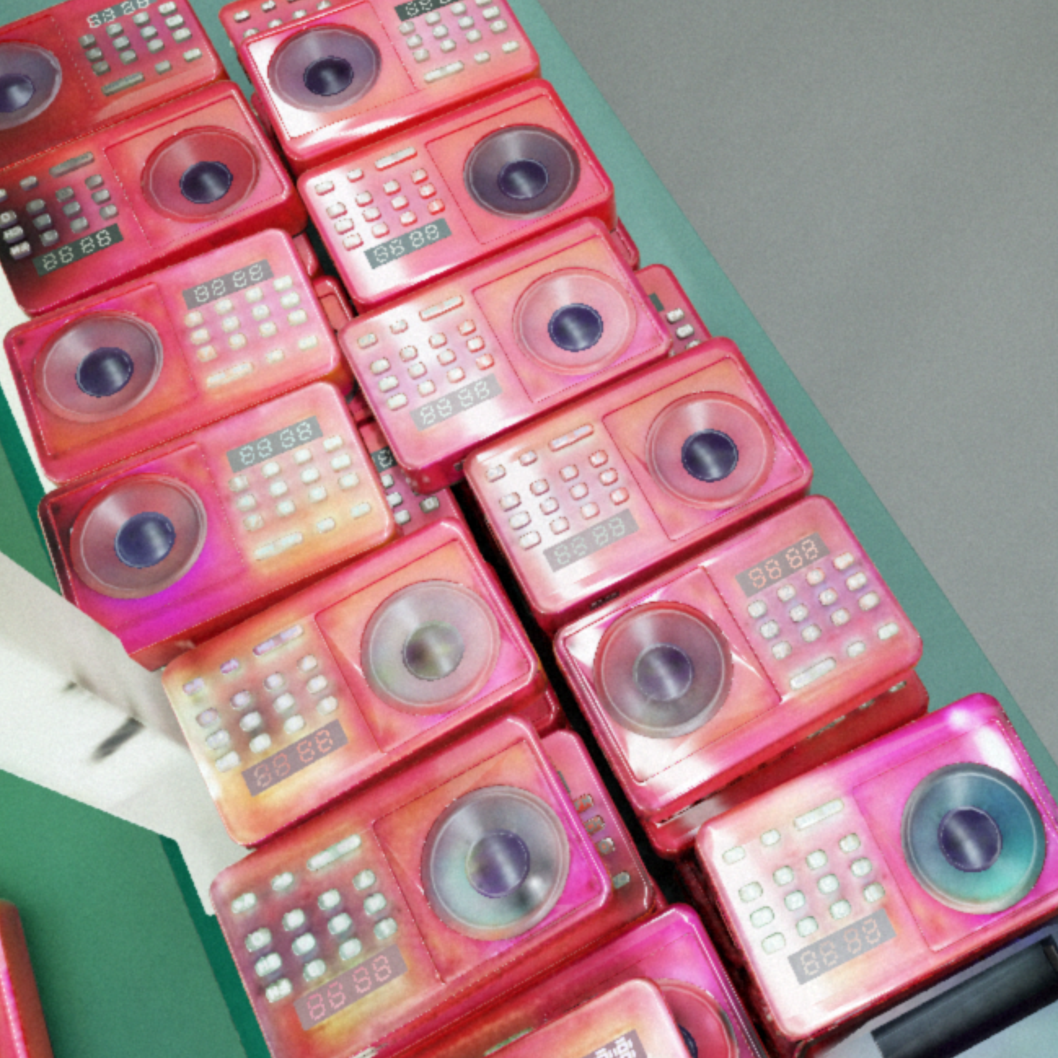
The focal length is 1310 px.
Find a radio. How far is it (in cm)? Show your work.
Location: (331, 890)
Edges: (246, 991), (576, 810)
Span in the image = √((576 − 246)² + (991 − 810)²) = 376 px
Real span ≈ 11.3 cm
Distance = focal length × real span / span in the image = 1310 × 11.3 / 376 = 39.4 cm
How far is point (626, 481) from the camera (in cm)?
47.4
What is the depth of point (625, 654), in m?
0.45
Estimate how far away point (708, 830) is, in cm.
42.4
